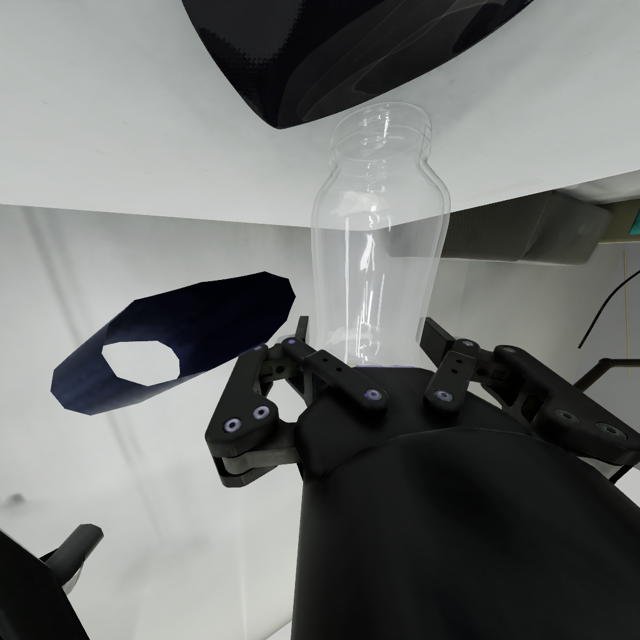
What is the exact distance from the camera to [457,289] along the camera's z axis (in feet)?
3.39

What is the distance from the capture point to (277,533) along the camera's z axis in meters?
0.93

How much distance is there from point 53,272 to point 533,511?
749 mm

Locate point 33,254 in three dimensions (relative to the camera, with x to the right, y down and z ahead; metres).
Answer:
(-0.600, -0.138, 0.421)

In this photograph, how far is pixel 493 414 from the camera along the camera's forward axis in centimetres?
7.3

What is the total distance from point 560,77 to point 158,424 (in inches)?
34.91

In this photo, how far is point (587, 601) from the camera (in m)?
0.02

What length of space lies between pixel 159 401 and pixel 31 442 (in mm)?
263

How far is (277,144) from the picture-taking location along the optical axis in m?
0.13

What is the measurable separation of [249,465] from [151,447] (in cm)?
80.1

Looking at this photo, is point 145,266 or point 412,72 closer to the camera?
point 412,72

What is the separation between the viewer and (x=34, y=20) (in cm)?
6.5

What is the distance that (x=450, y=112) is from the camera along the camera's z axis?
0.10 meters

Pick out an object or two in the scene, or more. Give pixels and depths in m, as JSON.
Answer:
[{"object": "clear container", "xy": [377, 174], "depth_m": 0.097}]

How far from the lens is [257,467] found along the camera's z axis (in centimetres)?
7.2

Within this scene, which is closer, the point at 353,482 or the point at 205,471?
the point at 353,482

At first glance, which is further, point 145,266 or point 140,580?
point 140,580

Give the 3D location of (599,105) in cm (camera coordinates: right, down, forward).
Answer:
(13.9, -10.6, 10.0)
